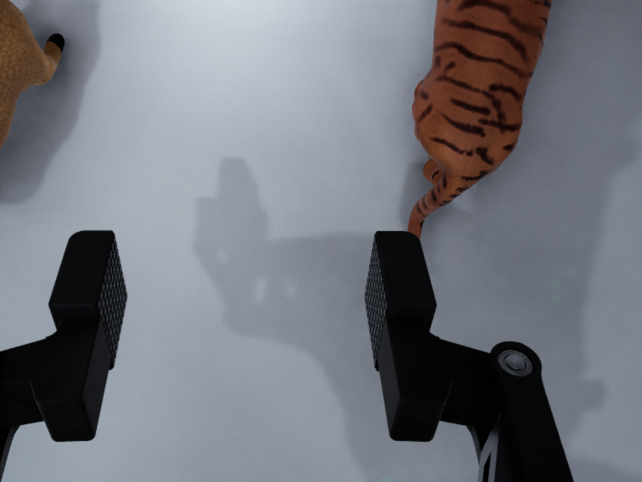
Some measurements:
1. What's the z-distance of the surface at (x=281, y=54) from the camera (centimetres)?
18.7
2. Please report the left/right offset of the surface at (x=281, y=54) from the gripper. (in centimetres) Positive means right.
+0.9
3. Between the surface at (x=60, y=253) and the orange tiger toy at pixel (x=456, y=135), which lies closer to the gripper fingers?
orange tiger toy at pixel (x=456, y=135)
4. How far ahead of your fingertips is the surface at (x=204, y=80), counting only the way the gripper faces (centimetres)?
8.7
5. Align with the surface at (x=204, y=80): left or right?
left
